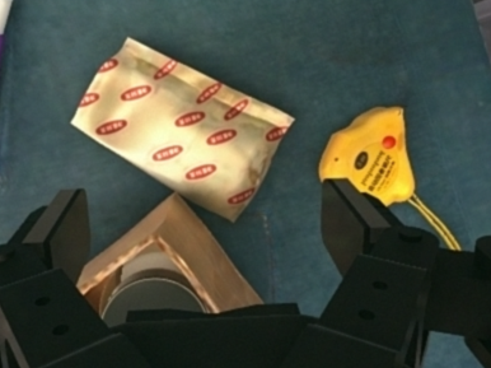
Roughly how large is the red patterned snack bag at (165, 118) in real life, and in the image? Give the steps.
Actual span ≈ 14.8 cm
Endpoints: (93, 81), (266, 172)
Span in pixels = √((266 − 93)² + (172 − 81)²) = 195 px
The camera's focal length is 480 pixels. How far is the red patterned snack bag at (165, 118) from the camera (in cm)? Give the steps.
Distance from the camera = focal length × actual span / span in pixels = 480 × 14.8 / 195 = 36.4 cm
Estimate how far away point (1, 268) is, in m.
0.099
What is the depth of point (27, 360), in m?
0.066
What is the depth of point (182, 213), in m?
0.340
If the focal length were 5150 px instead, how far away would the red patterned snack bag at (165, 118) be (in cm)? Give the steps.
Distance from the camera = focal length × actual span / span in pixels = 5150 × 14.8 / 195 = 390.9 cm
